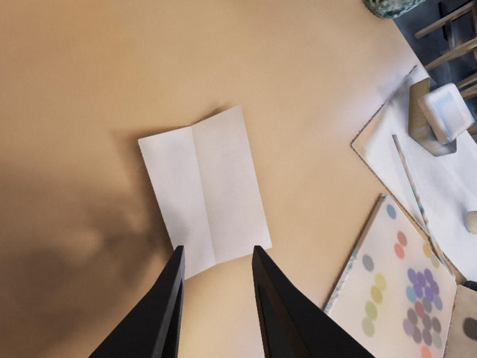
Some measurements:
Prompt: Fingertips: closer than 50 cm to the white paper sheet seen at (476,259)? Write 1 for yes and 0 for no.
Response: 1

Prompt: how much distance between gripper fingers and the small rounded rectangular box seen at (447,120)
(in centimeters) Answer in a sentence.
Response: The straight-line distance between the gripper tips and the small rounded rectangular box seen at (447,120) is 30.3 cm.

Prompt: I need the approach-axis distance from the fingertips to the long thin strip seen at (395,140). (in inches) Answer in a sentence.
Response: To be level with the long thin strip seen at (395,140), the gripper must still advance 6.3 in.

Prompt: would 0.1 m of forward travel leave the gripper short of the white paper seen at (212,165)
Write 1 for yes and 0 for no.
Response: 0

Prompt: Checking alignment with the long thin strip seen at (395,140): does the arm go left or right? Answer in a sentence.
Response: From the hand's current position, the long thin strip seen at (395,140) is to the right.

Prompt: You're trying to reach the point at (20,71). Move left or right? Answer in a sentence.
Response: Relative to the end effector, the point at (20,71) falls on the left.

